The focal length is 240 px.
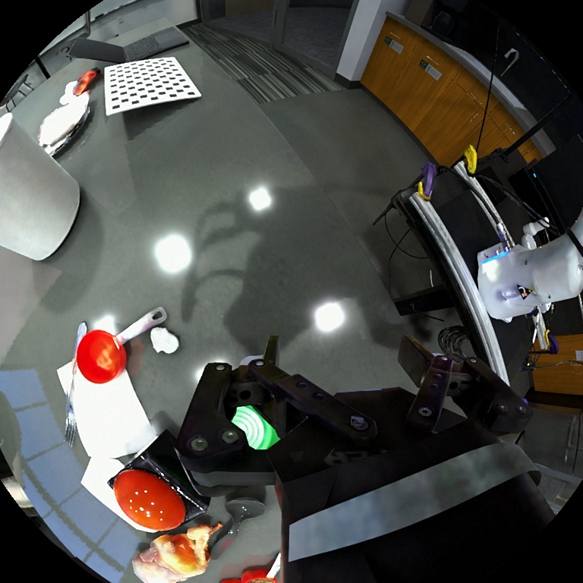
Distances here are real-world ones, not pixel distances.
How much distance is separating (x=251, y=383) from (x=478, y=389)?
4.88 inches

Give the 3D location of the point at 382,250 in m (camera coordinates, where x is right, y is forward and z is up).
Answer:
(0.549, 1.350, 0.248)

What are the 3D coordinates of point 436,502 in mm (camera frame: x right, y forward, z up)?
(23, 22, -33)

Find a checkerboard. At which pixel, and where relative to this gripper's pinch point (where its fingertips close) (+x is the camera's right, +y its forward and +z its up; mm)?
(152,82), offset (-343, 149, 498)

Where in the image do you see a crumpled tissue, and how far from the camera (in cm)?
(164, 336), 26.7 cm

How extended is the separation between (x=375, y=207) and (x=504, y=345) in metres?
1.189

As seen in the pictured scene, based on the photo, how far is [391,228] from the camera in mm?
1386

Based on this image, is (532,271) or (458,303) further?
(458,303)

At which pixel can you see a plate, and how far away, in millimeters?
(77, 126), 293 millimeters

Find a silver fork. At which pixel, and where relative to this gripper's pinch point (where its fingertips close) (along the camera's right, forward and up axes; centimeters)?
[70, 411], offset (-38.8, 6.0, -15.6)

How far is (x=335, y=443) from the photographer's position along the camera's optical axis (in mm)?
66

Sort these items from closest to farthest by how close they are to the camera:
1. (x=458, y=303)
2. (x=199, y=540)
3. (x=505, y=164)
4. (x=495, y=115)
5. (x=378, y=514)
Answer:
(x=378, y=514), (x=199, y=540), (x=458, y=303), (x=505, y=164), (x=495, y=115)

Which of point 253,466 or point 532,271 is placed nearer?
point 253,466

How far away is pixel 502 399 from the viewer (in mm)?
67

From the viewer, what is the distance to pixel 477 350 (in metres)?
0.441

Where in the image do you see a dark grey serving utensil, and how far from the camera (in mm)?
(238, 514), 234 mm

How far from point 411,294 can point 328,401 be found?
86.6 centimetres

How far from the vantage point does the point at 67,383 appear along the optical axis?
231 millimetres

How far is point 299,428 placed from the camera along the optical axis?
0.245 feet

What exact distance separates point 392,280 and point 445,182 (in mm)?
874

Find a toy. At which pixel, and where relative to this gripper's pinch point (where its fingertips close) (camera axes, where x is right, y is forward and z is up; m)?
(199, 542), offset (-0.171, 0.021, -0.333)

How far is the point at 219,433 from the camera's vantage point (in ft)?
0.213

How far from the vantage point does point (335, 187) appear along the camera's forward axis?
1.391 metres
